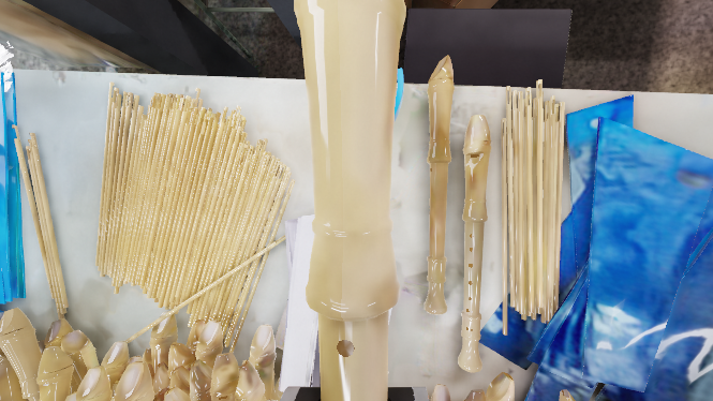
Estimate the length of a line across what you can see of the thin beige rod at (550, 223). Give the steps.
Physical size: about 28.4 cm
Endpoints: (548, 321), (553, 95)
Size in pixels = sqrt((553 - 548)^2 + (321 - 95)^2) = 226 px
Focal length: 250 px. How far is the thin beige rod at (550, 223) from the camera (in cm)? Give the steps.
Depth = focal length * physical size / size in pixels = 250 * 28.4 / 226 = 31.4 cm
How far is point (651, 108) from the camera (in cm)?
30.0
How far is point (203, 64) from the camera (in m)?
0.734
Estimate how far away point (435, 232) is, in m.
0.313
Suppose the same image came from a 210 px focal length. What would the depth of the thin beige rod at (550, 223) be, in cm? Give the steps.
Depth = focal length * physical size / size in pixels = 210 * 28.4 / 226 = 26.4 cm
